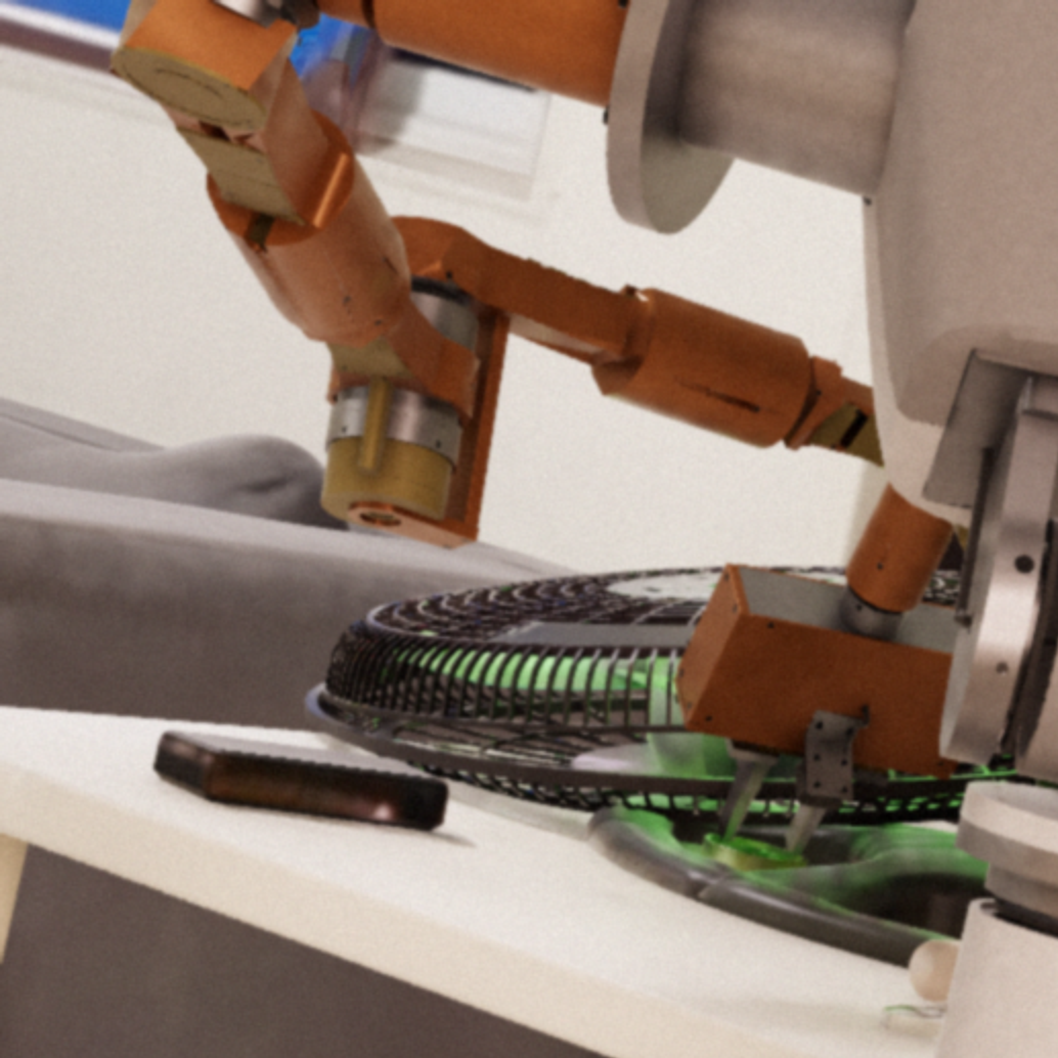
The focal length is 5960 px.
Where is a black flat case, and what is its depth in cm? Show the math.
Pixel: (260, 768)
Opposite edges: (153, 760), (448, 800)
Size in pixels = sqrt((448 - 153)^2 + (800 - 760)^2) = 298 px
Real size: about 15.6 cm
Distance = focal length * real size / size in pixels = 5960 * 15.6 / 298 = 312.0 cm
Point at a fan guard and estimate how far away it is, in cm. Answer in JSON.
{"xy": [623, 768], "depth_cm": 349.8}
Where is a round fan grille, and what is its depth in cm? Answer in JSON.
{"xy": [643, 600], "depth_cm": 341.4}
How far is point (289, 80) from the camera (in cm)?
252.5
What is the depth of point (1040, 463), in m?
2.333
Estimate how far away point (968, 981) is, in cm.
235.6
